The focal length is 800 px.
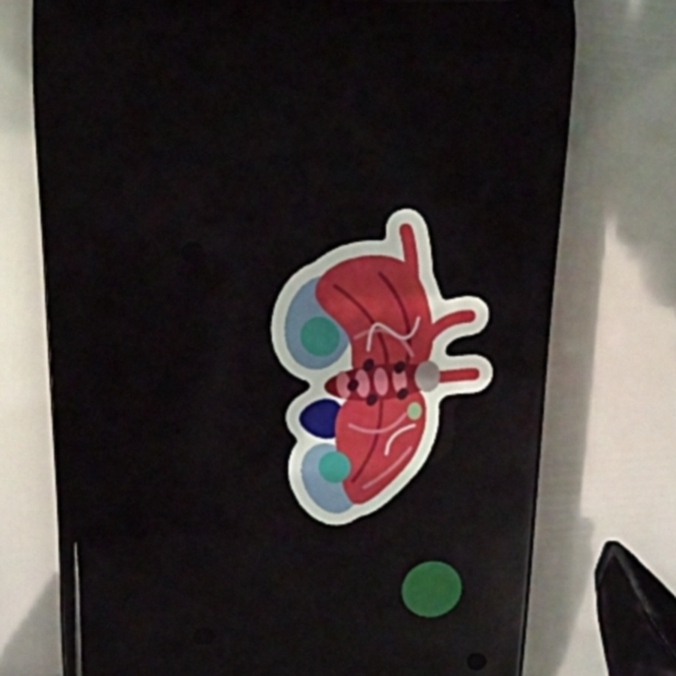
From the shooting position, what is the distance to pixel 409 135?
12.4 cm

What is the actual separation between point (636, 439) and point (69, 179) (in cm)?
11.8

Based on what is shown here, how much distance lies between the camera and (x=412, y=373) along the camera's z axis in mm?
130

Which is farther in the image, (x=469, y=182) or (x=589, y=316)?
(x=589, y=316)

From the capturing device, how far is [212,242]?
12.4 cm

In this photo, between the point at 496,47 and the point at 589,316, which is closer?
the point at 496,47

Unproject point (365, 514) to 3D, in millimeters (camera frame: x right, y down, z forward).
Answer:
(5, 30, 133)

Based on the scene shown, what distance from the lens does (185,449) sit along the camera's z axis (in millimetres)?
129

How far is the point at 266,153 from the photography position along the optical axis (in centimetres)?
12.3

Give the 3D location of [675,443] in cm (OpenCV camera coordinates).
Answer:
(6.7, 2.1, 16.4)

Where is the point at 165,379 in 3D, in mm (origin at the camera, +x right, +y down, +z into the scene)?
(-27, 7, 127)

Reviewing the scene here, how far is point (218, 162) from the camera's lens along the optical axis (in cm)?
12.3

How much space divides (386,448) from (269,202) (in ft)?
0.144

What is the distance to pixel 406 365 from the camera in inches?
5.10

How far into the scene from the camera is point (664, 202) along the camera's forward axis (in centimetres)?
15.6

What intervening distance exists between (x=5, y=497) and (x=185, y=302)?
68mm

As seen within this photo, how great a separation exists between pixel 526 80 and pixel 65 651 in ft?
0.390

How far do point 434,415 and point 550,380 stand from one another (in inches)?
1.56

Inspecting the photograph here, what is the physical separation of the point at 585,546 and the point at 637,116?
0.085 metres

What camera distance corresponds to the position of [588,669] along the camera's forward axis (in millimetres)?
172

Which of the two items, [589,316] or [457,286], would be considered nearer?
[457,286]
